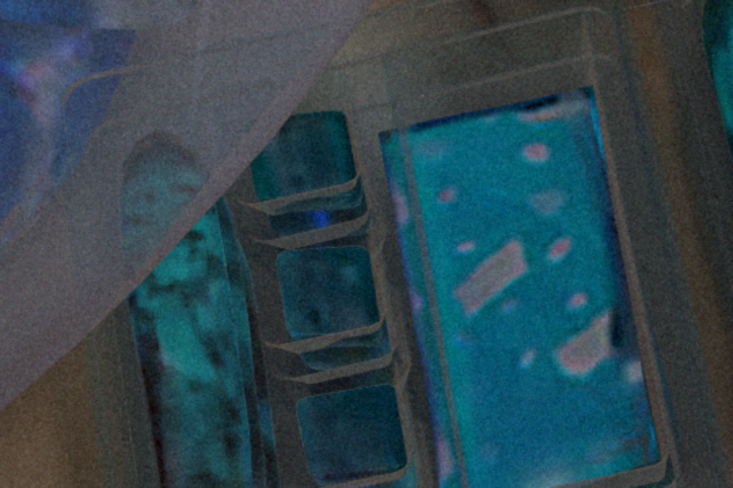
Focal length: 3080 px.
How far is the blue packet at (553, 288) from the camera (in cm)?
56.4
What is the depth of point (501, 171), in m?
0.56
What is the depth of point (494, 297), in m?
0.56
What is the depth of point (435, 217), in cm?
56.4
